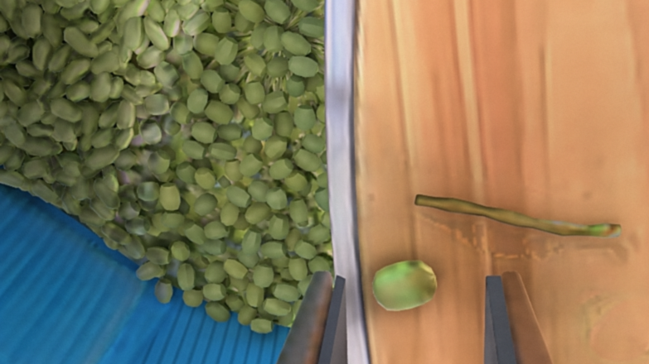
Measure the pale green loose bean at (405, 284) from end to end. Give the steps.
Physical size ≈ 1.4 cm
Opposite edges: (373, 291), (435, 279)
Size in the image = √((435 − 373)² + (291 − 279)²) = 63 px
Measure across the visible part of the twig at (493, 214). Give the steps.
Physical size ≈ 4.3 cm
Opposite edges: (414, 202), (619, 235)
Size in the image = √((619 − 414)² + (235 − 202)²) = 208 px
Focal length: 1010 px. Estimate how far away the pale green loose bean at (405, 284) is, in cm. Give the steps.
Distance = focal length × physical size ÷ size in the image = 1010 × 1.4 ÷ 63 = 22.4 cm
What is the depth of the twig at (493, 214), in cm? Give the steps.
Distance = focal length × physical size ÷ size in the image = 1010 × 4.3 ÷ 208 = 20.9 cm
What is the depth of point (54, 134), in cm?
50.6
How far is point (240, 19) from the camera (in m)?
0.490
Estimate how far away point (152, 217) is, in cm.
53.2
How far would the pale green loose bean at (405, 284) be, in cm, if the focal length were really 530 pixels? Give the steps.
Distance = focal length × physical size ÷ size in the image = 530 × 1.4 ÷ 63 = 11.8 cm
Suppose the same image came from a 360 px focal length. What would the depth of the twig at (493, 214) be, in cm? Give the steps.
Distance = focal length × physical size ÷ size in the image = 360 × 4.3 ÷ 208 = 7.4 cm
